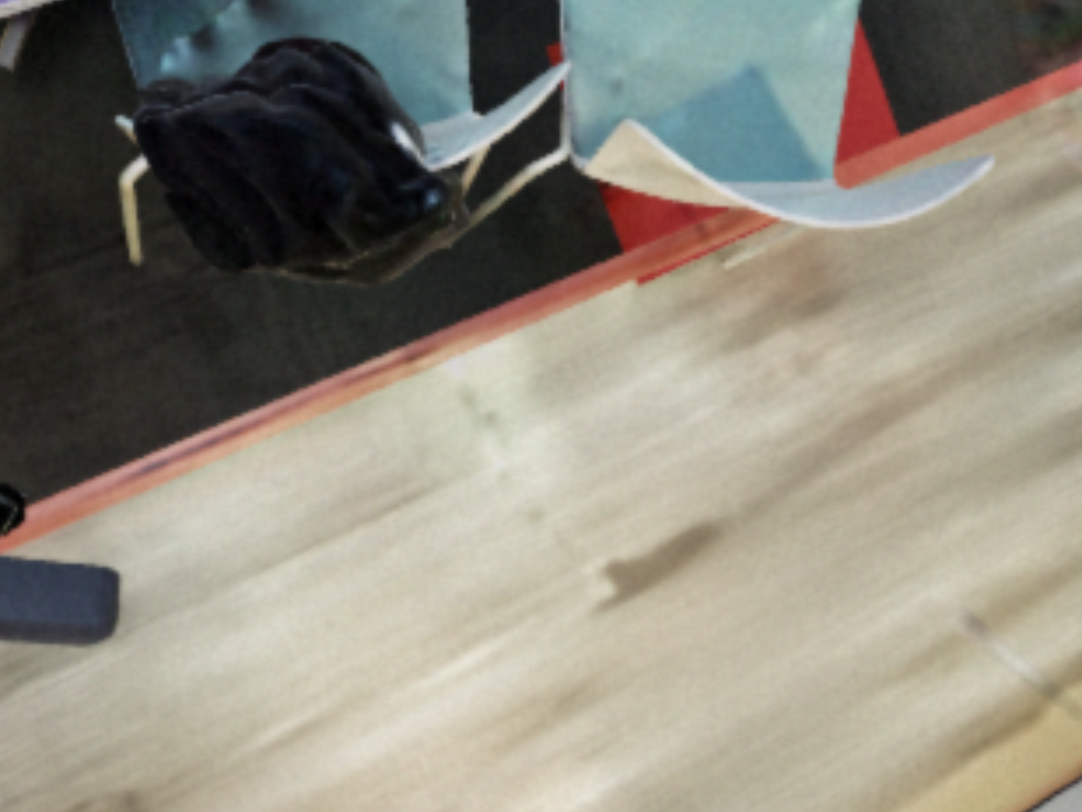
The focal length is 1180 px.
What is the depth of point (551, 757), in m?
2.028
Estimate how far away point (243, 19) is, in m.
1.444
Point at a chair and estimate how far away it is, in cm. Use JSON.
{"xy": [737, 22], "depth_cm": 163.0}
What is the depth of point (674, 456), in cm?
210.4
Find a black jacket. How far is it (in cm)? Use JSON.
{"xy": [274, 173], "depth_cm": 98.8}
